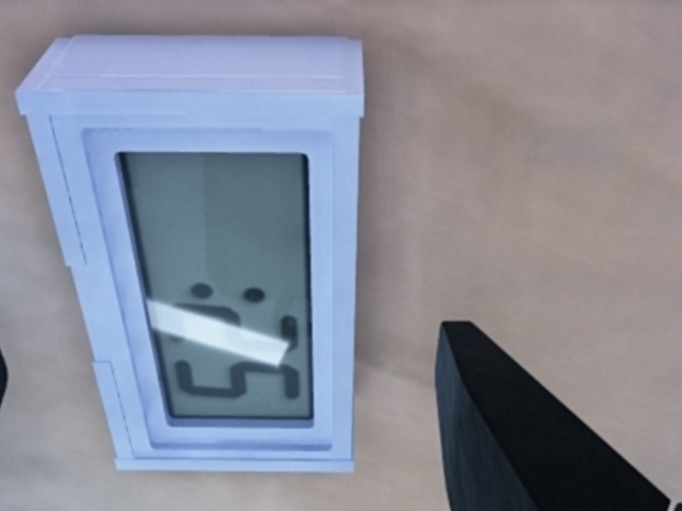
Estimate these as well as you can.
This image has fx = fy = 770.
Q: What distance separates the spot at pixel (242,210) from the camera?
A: I'd estimate 8.9 centimetres.
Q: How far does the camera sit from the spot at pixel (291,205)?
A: The camera is 8.8 centimetres from the spot at pixel (291,205).
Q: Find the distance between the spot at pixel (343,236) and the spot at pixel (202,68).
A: About 2.4 centimetres.
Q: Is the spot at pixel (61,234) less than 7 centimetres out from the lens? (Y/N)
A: N.
